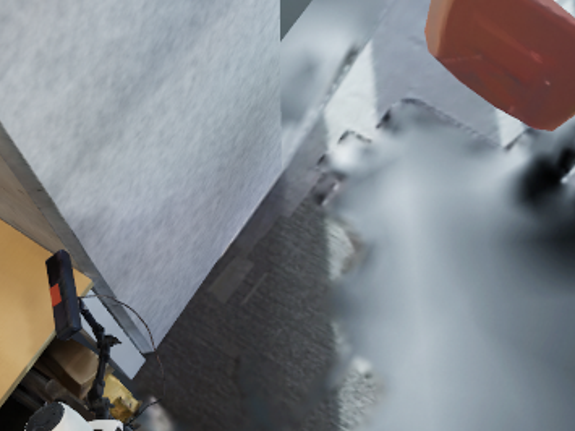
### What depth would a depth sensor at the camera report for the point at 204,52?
5.7 feet.

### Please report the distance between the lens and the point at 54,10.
3.9 feet.

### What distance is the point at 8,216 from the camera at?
5.8 feet.

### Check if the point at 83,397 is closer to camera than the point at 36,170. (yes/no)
No.

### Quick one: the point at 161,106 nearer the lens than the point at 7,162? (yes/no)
No.

